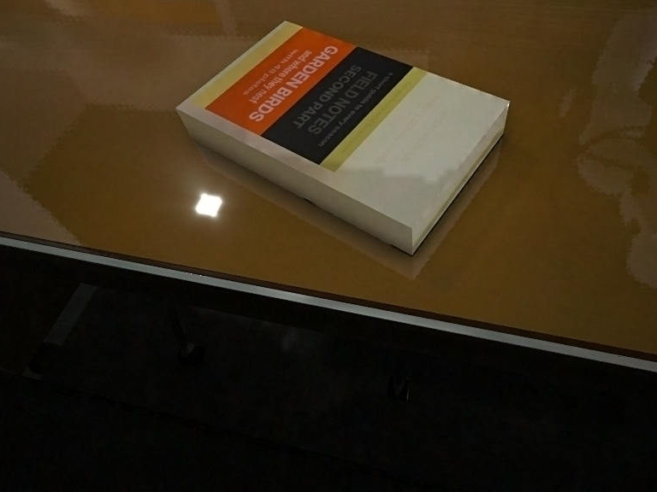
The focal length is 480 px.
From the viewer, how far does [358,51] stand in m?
0.385

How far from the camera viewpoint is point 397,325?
31.8 centimetres

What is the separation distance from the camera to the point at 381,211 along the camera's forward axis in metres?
0.293

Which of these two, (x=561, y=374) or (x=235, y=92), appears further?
(x=235, y=92)

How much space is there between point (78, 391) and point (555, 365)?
1056 millimetres

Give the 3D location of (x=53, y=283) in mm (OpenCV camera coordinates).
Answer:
(-624, 84, 1150)

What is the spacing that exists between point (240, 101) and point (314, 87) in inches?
2.25

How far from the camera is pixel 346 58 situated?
0.382 m

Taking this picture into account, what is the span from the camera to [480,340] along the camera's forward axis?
0.987 feet

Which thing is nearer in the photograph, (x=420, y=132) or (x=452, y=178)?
(x=452, y=178)

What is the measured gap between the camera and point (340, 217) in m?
0.335

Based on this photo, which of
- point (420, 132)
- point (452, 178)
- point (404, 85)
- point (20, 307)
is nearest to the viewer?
point (452, 178)

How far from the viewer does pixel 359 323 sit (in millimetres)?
334

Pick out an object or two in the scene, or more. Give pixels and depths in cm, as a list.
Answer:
- book (382, 127): 33.3 cm

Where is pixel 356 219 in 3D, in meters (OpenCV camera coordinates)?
(0.019, -0.018, 0.321)

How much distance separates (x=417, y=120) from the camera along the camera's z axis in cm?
33.2

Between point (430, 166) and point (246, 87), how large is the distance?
16.6 cm

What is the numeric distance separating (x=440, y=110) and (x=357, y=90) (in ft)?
0.220
